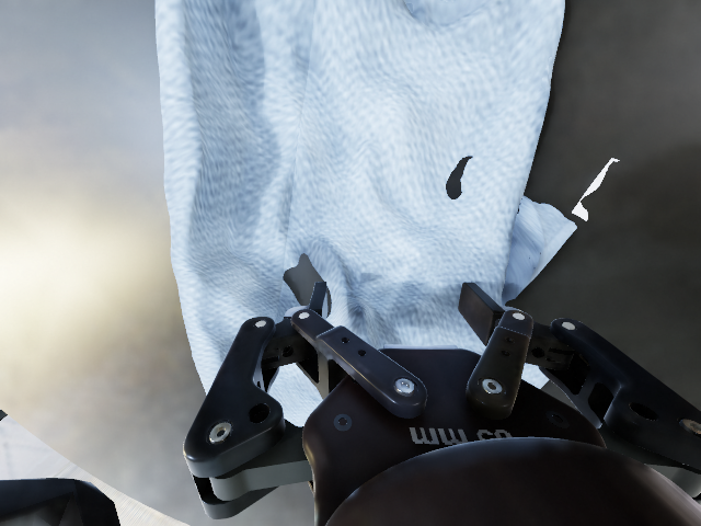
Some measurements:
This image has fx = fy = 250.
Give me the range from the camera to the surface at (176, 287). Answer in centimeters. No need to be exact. 25cm.
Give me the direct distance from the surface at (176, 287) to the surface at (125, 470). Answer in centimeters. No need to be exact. 46cm.
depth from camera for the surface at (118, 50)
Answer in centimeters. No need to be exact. 18cm.
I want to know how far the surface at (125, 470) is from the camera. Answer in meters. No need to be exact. 0.44m.
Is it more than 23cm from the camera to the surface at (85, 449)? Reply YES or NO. YES.
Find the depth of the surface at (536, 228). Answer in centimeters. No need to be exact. 15cm.
